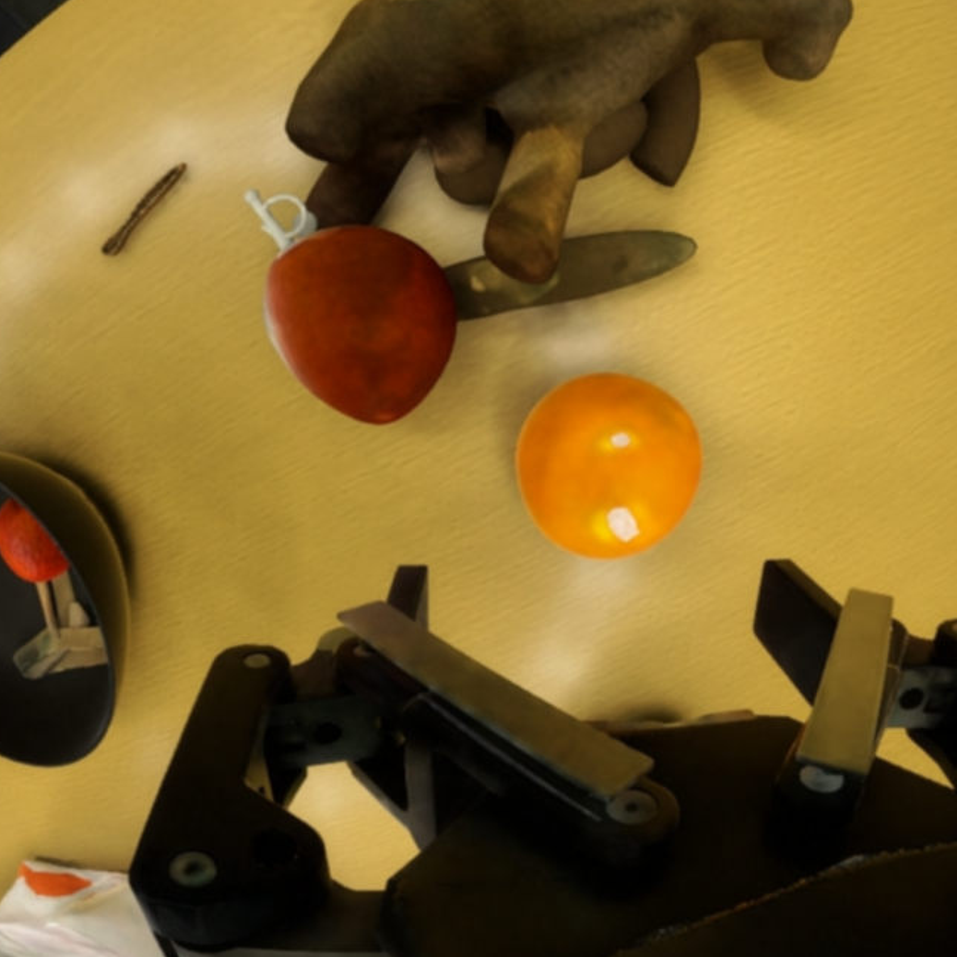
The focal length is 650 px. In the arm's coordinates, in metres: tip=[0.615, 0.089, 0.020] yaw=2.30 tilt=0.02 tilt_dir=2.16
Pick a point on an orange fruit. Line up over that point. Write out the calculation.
Orange fruit: at (607, 494)
Where the gripper would land: (554, 496)
Error right in the picture ≈ 0.020 m
Error up in the picture ≈ 0.003 m
Picture right, in the arm's axes = (cos(yaw), sin(yaw)) = (cos(2.30), sin(2.30)) = (-0.666, 0.746)
Picture up, in the arm's axes = (-sin(yaw), cos(yaw)) = (-0.746, -0.666)
Move = error right × picture right + error up × picture up = 0.020 × (-0.666, 0.746) + 0.003 × (-0.746, -0.666) = (-0.016, 0.013) m
Goal = tip + move = (0.615, 0.089) + (-0.016, 0.013) = (0.599, 0.102) m
Length of the move = √((-0.016)² + 0.013²) = 0.021 m
Lined up already (within 0.02 m)? 0.021 ≥ 0.02, so no
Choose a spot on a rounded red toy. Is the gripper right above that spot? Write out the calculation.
Rounded red toy: at (358, 350)
Where the gripper would land: (554, 496)
Error right in the picture ≈ -0.068 m
Error up in the picture ≈ 0.056 m
Picture right, in the arm's axes = (cos(yaw), sin(yaw)) = (cos(2.30), sin(2.30)) = (-0.666, 0.746)
Picture up, in the arm's axes = (-sin(yaw), cos(yaw)) = (-0.746, -0.666)
Move = error right × picture right + error up × picture up = -0.068 × (-0.666, 0.746) + 0.056 × (-0.746, -0.666) = (0.004, -0.088) m
Goal = tip + move = (0.615, 0.089) + (0.004, -0.088) = (0.619, 0.001) m
Length of the move = √(0.004² + (-0.088)²) = 0.088 m
Lined up (within 0.02 m)? 0.088 ≥ 0.02, so no
